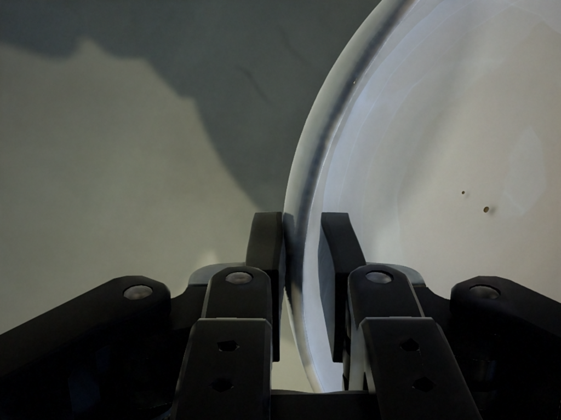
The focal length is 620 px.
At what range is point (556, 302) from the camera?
0.351ft

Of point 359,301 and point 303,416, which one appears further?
point 359,301

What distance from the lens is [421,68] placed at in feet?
0.601

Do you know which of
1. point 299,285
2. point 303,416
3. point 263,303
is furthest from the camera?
point 299,285

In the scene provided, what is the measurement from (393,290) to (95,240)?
0.479ft

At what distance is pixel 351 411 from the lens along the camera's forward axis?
8.3 cm

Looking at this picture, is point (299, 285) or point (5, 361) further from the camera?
point (299, 285)

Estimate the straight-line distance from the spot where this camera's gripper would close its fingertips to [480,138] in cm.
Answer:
8.1

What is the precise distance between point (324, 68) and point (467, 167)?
0.212 feet

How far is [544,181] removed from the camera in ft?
0.718

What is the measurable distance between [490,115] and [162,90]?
0.111 metres

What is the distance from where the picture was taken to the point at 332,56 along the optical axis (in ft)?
0.750

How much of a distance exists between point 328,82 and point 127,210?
112mm

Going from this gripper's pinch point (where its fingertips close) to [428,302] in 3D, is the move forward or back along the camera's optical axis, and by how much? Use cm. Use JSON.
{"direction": "back", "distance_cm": 4.3}

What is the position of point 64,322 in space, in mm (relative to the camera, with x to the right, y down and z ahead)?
(-35, 18, 101)

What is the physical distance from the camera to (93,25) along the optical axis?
7.95 inches

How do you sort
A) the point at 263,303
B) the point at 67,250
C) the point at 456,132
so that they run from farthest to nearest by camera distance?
the point at 67,250, the point at 456,132, the point at 263,303

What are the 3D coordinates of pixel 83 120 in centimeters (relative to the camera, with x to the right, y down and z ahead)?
(-6.8, -3.1, 21.2)

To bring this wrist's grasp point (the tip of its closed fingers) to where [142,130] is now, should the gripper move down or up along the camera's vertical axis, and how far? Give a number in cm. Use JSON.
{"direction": "up", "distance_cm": 3.8}

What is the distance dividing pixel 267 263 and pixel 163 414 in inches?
1.41

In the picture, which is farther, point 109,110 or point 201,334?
point 109,110

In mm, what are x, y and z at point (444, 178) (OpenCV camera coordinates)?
(54, -11, 204)

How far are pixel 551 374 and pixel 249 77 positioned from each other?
151 mm

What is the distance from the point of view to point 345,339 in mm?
125

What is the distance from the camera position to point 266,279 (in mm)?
115

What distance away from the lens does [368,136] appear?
0.606ft

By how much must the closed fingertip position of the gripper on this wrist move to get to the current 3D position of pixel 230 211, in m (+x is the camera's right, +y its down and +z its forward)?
(-0.024, -0.009, 0.077)
